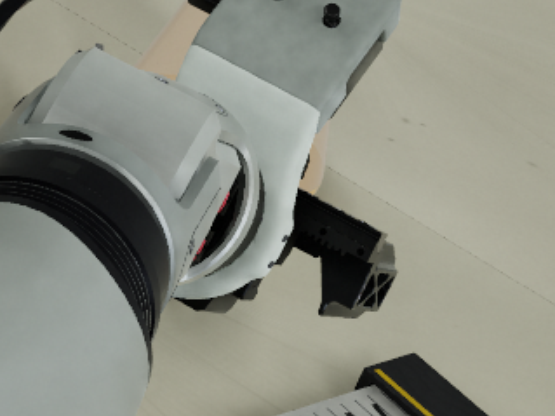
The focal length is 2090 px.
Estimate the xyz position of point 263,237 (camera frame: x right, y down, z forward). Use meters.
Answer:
(-0.004, 0.009, 0.651)

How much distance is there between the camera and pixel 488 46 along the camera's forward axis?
47.19 inches

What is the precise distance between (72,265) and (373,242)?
0.225 meters

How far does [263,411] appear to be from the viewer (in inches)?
31.62

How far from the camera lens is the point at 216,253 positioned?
24.20 inches

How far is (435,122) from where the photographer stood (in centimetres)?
108.4

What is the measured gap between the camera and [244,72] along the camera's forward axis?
0.653 metres

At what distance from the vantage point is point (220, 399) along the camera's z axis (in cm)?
79.9

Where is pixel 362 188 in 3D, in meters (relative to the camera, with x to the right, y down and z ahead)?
(0.040, -0.009, 0.991)

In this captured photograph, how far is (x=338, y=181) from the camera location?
0.987 metres

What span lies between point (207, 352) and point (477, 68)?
392 mm

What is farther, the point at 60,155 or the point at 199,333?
the point at 199,333

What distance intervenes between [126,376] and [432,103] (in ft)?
2.163

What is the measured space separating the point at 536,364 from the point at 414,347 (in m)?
0.060

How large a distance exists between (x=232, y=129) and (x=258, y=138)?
47 mm

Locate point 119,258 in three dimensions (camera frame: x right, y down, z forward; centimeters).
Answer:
(-3.6, 1.2, 47.6)

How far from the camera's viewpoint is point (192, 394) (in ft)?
2.609

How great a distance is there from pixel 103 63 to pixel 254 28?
12.9cm

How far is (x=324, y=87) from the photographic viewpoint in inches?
25.47
